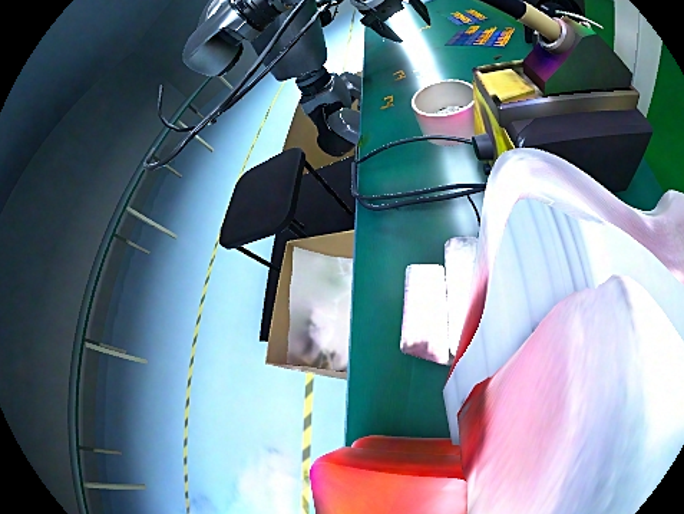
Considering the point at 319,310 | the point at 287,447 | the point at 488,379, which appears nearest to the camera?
the point at 488,379

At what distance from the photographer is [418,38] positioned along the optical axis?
18.35 inches

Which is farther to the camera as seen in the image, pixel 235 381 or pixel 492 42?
pixel 235 381

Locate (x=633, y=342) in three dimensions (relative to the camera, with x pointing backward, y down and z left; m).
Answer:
(-0.044, 0.028, -0.096)

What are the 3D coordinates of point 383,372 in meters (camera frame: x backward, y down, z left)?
(-0.224, 0.107, -0.038)

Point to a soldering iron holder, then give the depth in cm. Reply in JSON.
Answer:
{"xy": [570, 63], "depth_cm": 10.1}

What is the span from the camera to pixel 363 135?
0.38 metres

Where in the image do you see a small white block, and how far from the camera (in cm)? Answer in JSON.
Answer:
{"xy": [425, 282], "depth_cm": 19.2}

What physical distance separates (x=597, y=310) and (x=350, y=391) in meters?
0.22

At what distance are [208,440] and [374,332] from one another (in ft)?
5.52

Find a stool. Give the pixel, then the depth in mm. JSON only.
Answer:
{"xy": [274, 180], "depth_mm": 934}

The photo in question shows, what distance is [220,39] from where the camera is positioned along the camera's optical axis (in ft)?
0.72

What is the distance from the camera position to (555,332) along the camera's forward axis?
0.08m

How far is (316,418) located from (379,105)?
1.13 m

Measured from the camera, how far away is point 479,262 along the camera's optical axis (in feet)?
0.44

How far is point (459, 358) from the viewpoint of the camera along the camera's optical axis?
135 mm

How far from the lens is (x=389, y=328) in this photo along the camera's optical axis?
9.45 inches

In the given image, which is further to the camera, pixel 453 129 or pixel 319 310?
pixel 319 310

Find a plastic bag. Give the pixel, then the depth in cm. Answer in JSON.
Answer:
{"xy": [519, 283], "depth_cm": 10.4}

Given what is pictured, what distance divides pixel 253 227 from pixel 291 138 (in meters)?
1.49

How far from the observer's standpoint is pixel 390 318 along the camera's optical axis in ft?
0.80
